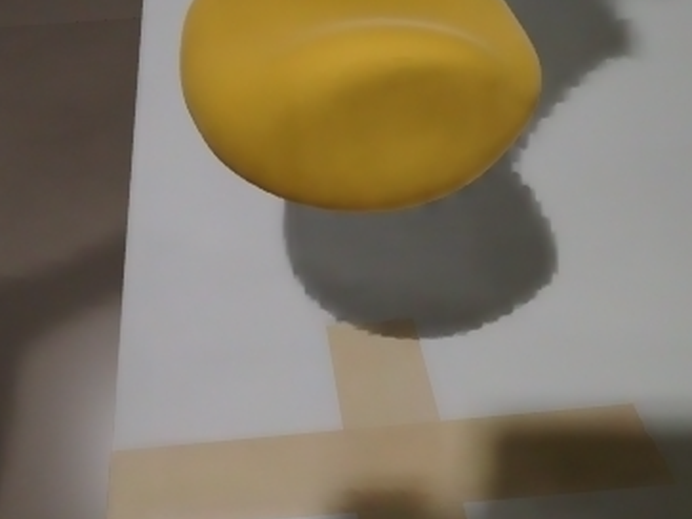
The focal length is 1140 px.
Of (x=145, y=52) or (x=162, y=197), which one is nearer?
(x=162, y=197)

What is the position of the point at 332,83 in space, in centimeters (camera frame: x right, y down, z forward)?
(-0.2, -2.9, 18.9)

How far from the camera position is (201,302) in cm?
30.5

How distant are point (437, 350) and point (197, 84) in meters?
0.107

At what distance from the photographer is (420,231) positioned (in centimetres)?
32.7

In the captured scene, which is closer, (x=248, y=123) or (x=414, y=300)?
(x=248, y=123)

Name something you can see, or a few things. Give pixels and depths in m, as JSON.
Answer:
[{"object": "yellow duck toy", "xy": [325, 119], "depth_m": 0.194}]

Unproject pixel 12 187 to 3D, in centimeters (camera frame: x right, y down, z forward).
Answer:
(-48.3, -10.4, 163.9)

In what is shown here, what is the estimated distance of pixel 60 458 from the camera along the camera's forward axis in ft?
4.091

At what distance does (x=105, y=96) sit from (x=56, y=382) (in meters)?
0.640

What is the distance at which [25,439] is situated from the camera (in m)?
1.269

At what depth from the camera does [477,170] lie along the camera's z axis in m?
0.216

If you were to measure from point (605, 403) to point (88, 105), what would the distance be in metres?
1.627

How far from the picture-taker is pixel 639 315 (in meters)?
0.299

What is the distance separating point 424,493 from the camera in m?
0.255

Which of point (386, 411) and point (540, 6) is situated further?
point (540, 6)

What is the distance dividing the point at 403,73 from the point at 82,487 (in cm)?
110.3

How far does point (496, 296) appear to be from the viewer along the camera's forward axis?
305mm
